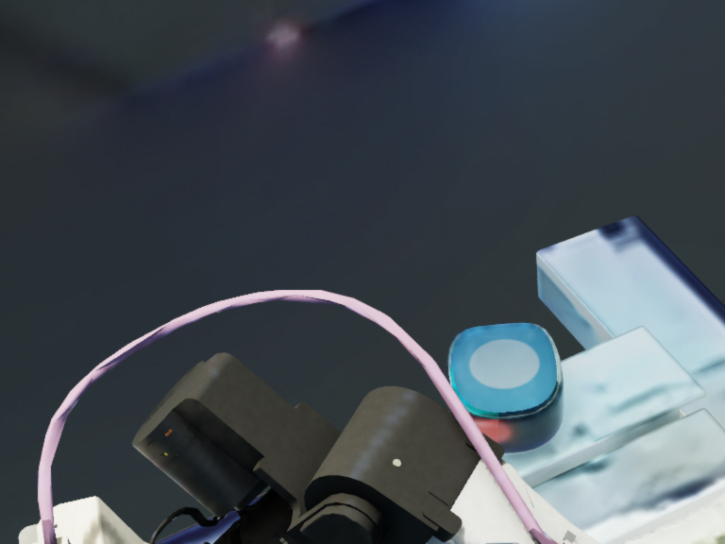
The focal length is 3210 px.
Of the spot at (218, 508) and the spot at (509, 370), the camera is farther from the spot at (509, 370).
The spot at (313, 480) is at a depth of 5.2 feet.
The distance from the spot at (503, 337) to the spot at (509, 370) is 0.1 feet.
